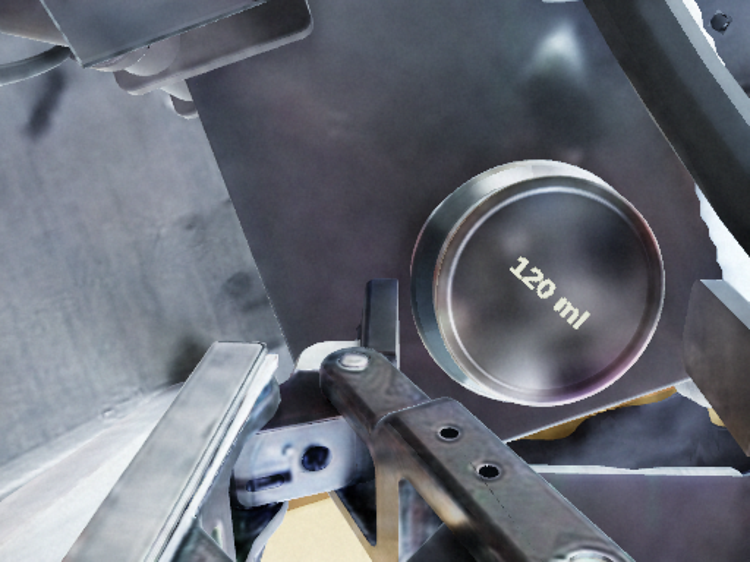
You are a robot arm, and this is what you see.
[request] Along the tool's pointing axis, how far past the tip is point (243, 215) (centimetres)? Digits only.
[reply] 5.9
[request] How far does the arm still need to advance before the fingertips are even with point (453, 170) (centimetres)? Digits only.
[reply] 6.3
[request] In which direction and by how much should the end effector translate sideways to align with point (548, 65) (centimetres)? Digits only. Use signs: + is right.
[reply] 1.1
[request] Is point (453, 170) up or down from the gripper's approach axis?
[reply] up
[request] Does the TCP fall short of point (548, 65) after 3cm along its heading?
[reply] Yes
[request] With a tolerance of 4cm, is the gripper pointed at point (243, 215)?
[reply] No
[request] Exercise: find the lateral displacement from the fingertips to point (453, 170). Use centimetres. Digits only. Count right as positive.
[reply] -1.7
